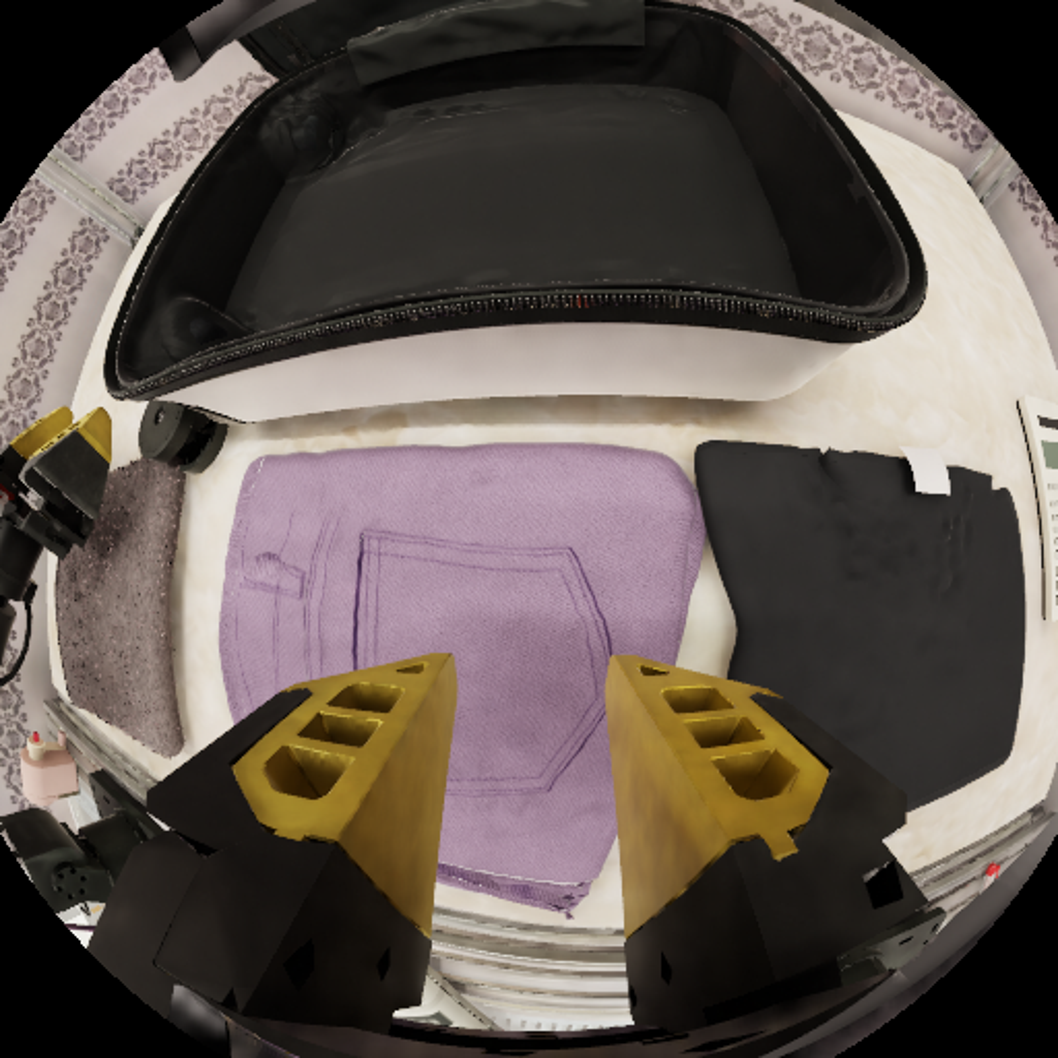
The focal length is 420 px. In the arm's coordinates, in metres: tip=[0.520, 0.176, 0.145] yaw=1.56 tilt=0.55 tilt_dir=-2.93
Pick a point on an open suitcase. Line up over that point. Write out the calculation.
Open suitcase: pixel (699, 189)
Where the gripper would land: (558, 625)
Error right in the picture ≈ 0.087 m
Error up in the picture ≈ 0.246 m
Picture right, in the arm's axes = (cos(yaw), sin(yaw)) = (cos(1.56), sin(1.56)) = (0.011, 1.000)
Picture up, in the arm's axes = (-sin(yaw), cos(yaw)) = (-1.000, 0.011)
Move = error right × picture right + error up × picture up = 0.087 × (0.011, 1.000) + 0.246 × (-1.000, 0.011) = (-0.245, 0.090) m
Target = tip + move = (0.520, 0.176) + (-0.245, 0.090) = (0.275, 0.266) m
Length of the move = √((-0.245)² + 0.090²) = 0.261 m
Lined up to begin with (within 0.02 m)? 0.261 ≥ 0.02, so no
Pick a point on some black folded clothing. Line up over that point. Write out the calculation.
Black folded clothing: pixel (821, 538)
Where the gripper would land: (558, 625)
Error right in the picture ≈ 0.120 m
Error up in the picture ≈ 0.037 m
Picture right, in the arm's axes = (cos(yaw), sin(yaw)) = (cos(1.56), sin(1.56)) = (0.011, 1.000)
Picture up, in the arm's axes = (-sin(yaw), cos(yaw)) = (-1.000, 0.011)
Move = error right × picture right + error up × picture up = 0.120 × (0.011, 1.000) + 0.037 × (-1.000, 0.011) = (-0.036, 0.120) m
Target = tip + move = (0.520, 0.176) + (-0.036, 0.120) = (0.484, 0.296) m
Length of the move = √((-0.036)² + 0.120²) = 0.125 m
Lined up to begin with (within 0.02 m)? 0.125 ≥ 0.02, so no
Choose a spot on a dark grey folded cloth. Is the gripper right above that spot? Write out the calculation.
Dark grey folded cloth: pixel (116, 589)
Where the gripper would land: (558, 625)
Error right in the picture ≈ -0.313 m
Error up in the picture ≈ -0.007 m, ignoring height (the point only appears above the landing spot because of the viewpoint)
Picture right, in the arm's axes = (cos(yaw), sin(yaw)) = (cos(1.56), sin(1.56)) = (0.011, 1.000)
Picture up, in the arm's axes = (-sin(yaw), cos(yaw)) = (-1.000, 0.011)
Move = error right × picture right + error up × picture up = -0.313 × (0.011, 1.000) + (-0.007) × (-1.000, 0.011) = (0.004, -0.313) m
Target = tip + move = (0.520, 0.176) + (0.004, -0.313) = (0.524, -0.137) m
Length of the move = √(0.004² + (-0.313)²) = 0.313 m
Lined up (within 0.02 m)? 0.313 ≥ 0.02, so no
